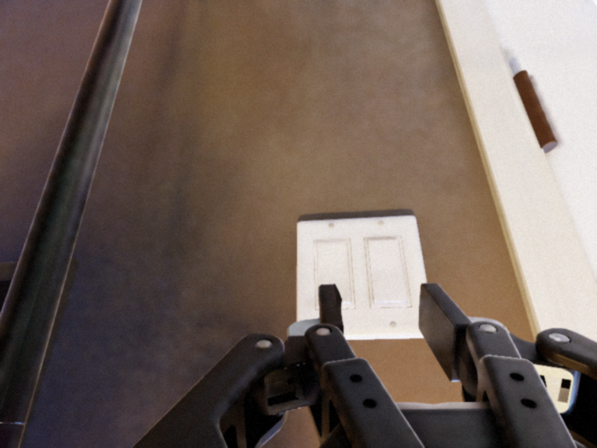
- Tell me how far into the scene the floor lamp seen at x=26, y=324 sits, measured from the camera. Round it.
- 17 centimetres
- Tell me how far into the scene point x=524, y=114 sits, measured from the camera. Round it.
- 41 centimetres
- Tell me how far into the scene point x=390, y=26 sits, measured from the camera. Round it.
- 52 centimetres
- Tell me how far into the scene point x=154, y=271 sits, measured from the camera. Round it.
- 38 centimetres
- Tell me how far into the scene point x=201, y=315 sits, measured from the camera. Round it.
- 35 centimetres
- Tell me how far into the scene point x=483, y=276 sits, measured from the camera. Round it.
- 34 centimetres
